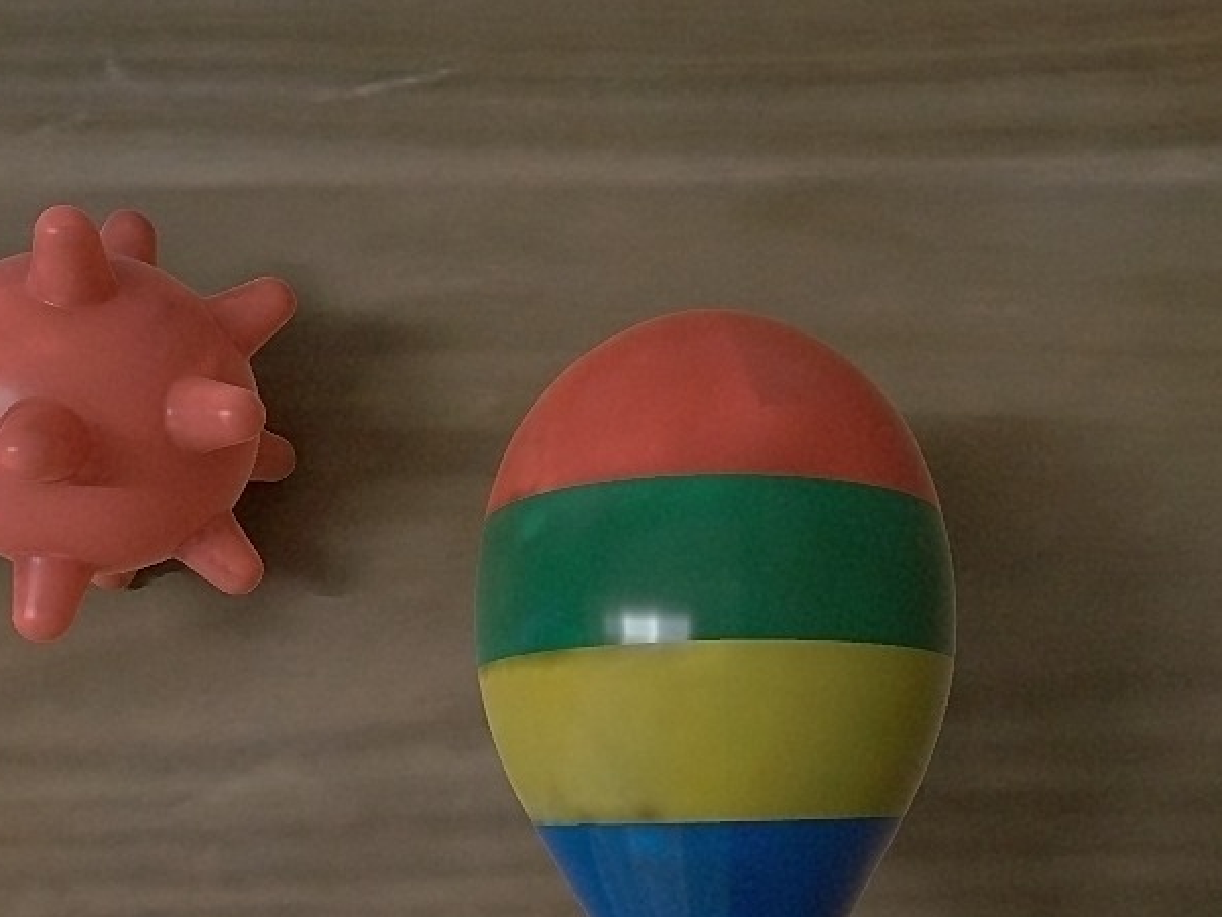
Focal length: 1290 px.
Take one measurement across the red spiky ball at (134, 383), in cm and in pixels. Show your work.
Physical span: about 6.1 cm
Edges: (134, 211), (134, 575)
Apparent span = 575 - 211 = 364 px
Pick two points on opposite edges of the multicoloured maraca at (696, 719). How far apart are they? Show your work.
Physical span: about 5.0 cm
Edges: (487, 719), (942, 719)
Apparent span = 942 - 487 = 455 px
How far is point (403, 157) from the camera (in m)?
0.253
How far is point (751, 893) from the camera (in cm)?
13.3
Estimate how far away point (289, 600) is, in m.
0.227
